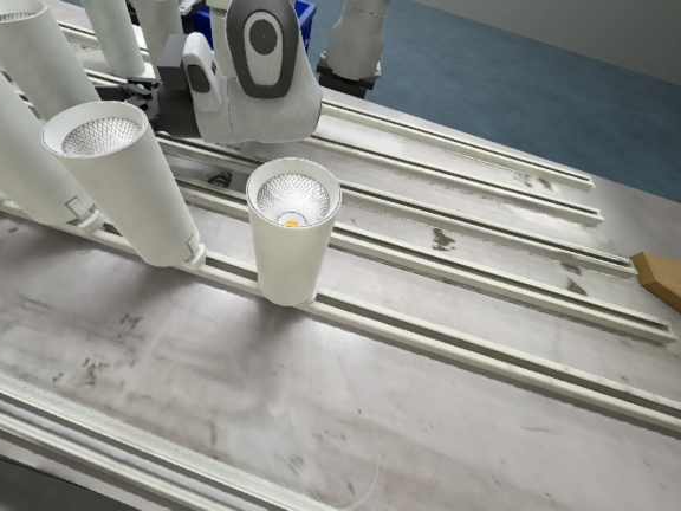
What's the spatial distance between the spot at (122, 230) and the spot at (41, 153), in mm?
It comes to 126 mm.

The spot at (41, 153) vs the spot at (143, 155), which is nearer the lens?
The spot at (143, 155), I think.

How much more depth does the spot at (164, 118) have than the spot at (122, 230), in mm?
Estimated 93 mm.

What's the camera depth reading for the spot at (33, 34), in mm?
225 mm from the camera.

Pick the farther one: the spot at (214, 25) or the spot at (43, 39).
The spot at (214, 25) is farther.

How far from the spot at (164, 118) is the spot at (33, 34), in mm?
About 135 mm apart.

Say how far the spot at (214, 25) is from the spot at (43, 39). (in mm)
I get 287 mm.

